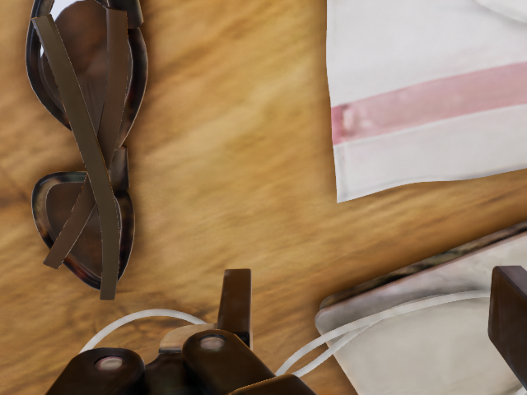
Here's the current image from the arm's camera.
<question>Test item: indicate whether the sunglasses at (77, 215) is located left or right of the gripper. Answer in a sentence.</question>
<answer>I'm going with left.</answer>
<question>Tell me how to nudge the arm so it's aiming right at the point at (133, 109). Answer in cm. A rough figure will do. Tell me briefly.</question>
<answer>Just 8 centimetres to the left and 4 centimetres up.</answer>
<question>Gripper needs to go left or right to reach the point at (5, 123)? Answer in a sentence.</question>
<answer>That's left.</answer>
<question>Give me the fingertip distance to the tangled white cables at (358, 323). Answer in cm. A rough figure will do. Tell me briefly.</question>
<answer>Estimated at 11 centimetres.</answer>
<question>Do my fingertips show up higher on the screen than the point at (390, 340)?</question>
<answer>Yes.</answer>
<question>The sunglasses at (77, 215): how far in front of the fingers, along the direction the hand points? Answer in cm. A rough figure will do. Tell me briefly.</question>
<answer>Something like 8 centimetres.</answer>
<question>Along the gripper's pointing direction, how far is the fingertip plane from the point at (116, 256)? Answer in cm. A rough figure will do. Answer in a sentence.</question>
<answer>It's 9 centimetres.</answer>
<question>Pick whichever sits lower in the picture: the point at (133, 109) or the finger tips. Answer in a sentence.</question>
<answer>In the picture, the finger tips appear lower than the point at (133, 109).</answer>
